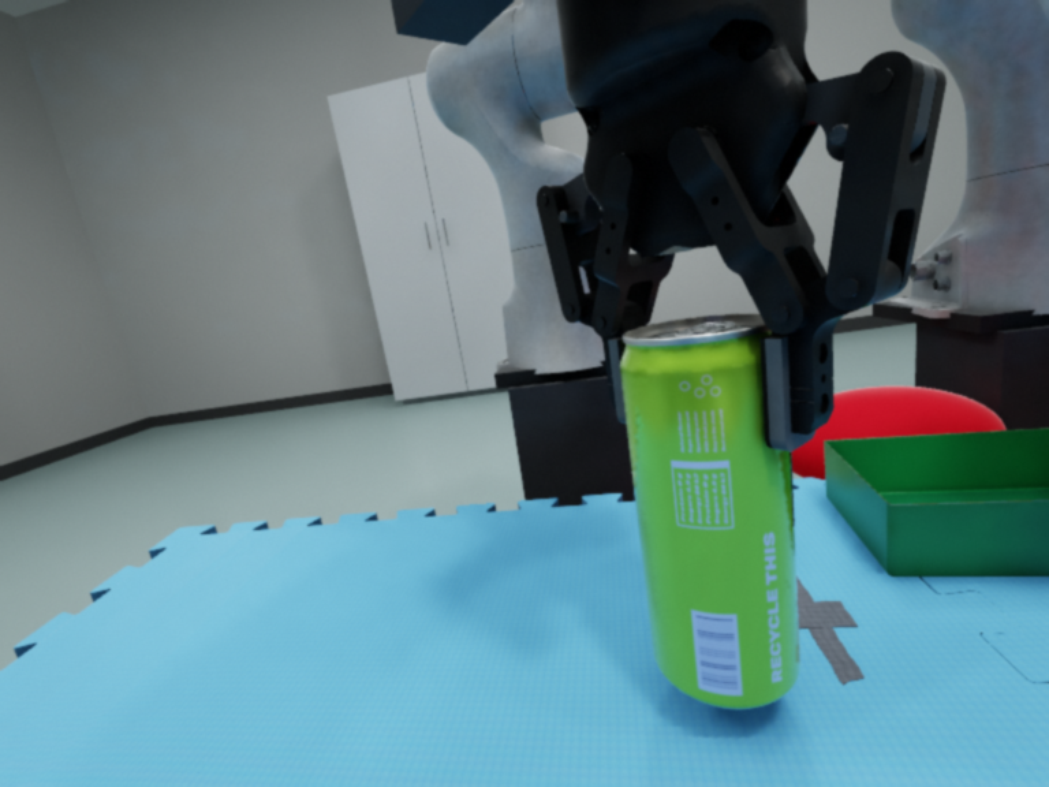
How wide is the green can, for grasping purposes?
2.2 in

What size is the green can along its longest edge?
5.7 in

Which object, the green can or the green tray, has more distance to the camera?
the green tray

